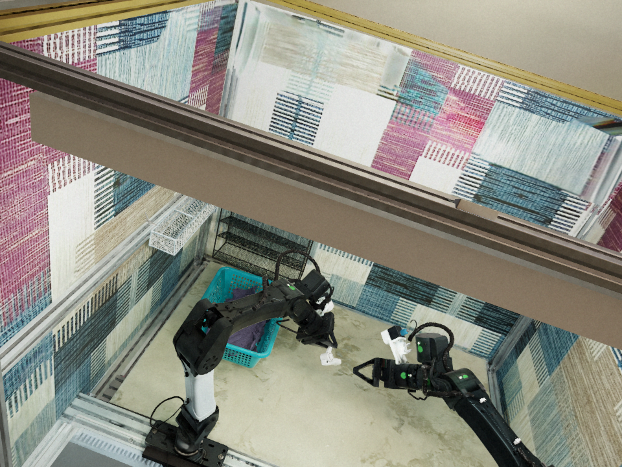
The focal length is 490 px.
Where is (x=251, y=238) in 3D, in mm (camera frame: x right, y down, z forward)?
(-220, 18, 1803)

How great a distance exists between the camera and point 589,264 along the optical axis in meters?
0.491

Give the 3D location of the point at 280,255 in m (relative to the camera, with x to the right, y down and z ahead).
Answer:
(-0.082, 0.059, 1.292)

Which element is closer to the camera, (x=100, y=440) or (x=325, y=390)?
(x=100, y=440)

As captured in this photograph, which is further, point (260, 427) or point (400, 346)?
point (260, 427)

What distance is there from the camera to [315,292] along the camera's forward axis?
3.944ft

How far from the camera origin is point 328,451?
1328 mm

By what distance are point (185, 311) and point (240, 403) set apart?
0.392m

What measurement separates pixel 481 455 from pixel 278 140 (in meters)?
1.326

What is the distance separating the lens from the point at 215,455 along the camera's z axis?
1205 mm

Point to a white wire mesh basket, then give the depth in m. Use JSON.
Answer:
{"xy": [155, 233], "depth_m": 1.277}

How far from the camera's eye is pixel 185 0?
1052mm

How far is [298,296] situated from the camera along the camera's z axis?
112.1 centimetres

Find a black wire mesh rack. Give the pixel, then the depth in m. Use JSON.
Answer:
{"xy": [254, 244], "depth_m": 1.779}

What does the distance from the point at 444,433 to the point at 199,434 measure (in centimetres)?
76.5

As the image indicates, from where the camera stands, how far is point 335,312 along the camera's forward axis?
1810 millimetres

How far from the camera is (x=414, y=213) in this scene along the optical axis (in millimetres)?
495

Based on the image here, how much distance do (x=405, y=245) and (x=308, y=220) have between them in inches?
4.25

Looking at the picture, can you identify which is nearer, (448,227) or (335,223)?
(448,227)
